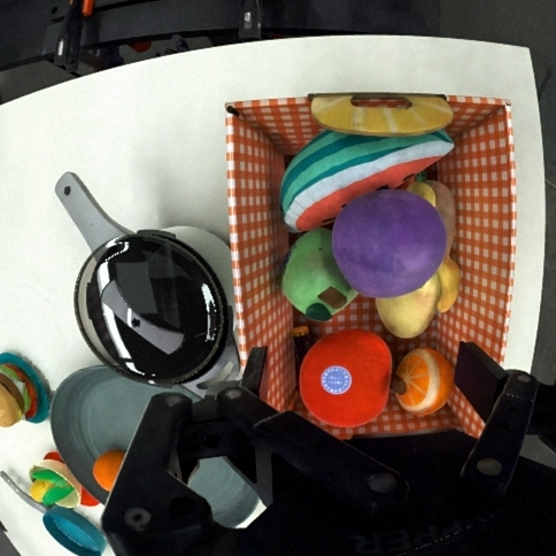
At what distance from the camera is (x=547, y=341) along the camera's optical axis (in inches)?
42.02

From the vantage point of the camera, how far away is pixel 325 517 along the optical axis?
0.065 meters

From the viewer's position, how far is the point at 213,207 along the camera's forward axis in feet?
1.003

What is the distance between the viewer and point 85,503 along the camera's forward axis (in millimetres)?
408

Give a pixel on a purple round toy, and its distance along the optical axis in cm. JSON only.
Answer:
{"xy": [376, 226], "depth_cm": 18.0}

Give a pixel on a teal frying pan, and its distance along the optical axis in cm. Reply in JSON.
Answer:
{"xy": [56, 524], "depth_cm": 45.2}

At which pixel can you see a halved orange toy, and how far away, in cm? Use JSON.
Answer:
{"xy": [419, 380], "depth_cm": 26.7}

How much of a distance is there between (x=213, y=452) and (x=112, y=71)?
33.6cm

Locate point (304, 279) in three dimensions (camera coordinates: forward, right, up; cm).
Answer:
(23.0, 1.7, -0.1)

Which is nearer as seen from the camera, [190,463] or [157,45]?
[190,463]

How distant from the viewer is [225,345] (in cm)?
24.5

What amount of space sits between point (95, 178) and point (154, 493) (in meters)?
0.316

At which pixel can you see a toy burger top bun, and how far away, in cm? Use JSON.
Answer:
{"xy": [7, 416], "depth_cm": 32.0}

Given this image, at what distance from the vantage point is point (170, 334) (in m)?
0.235

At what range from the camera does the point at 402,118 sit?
165 mm

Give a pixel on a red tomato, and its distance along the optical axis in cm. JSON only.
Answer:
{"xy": [357, 392], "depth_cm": 23.9}

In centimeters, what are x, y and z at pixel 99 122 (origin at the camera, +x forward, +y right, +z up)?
(29.6, -17.2, 14.5)

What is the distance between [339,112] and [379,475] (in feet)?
0.546

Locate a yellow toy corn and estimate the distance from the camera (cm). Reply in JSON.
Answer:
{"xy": [51, 488], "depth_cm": 36.1}

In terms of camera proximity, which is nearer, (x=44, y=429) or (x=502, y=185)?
(x=502, y=185)

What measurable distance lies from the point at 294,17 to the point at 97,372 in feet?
1.374

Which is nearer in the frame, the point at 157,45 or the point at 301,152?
the point at 301,152

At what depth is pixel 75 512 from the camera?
1.402 ft
